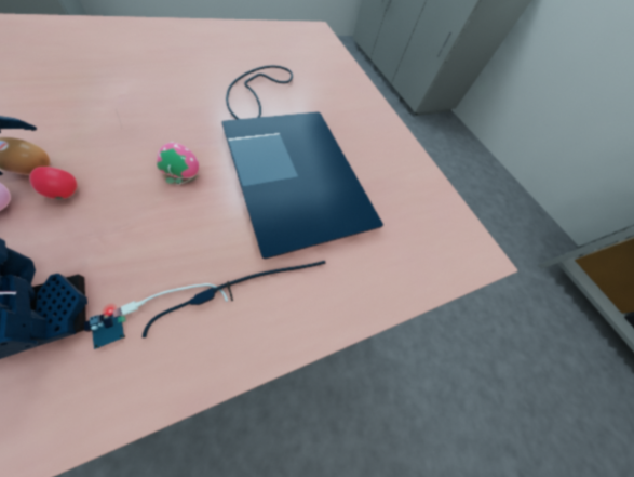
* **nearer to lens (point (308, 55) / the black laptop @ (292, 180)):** The black laptop @ (292, 180)
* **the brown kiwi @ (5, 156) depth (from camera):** 14 inches
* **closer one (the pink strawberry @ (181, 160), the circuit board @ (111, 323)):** The circuit board
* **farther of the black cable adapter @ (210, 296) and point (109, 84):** Point (109, 84)
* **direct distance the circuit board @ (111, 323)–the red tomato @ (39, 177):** 10 inches
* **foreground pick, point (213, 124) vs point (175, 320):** Point (175, 320)
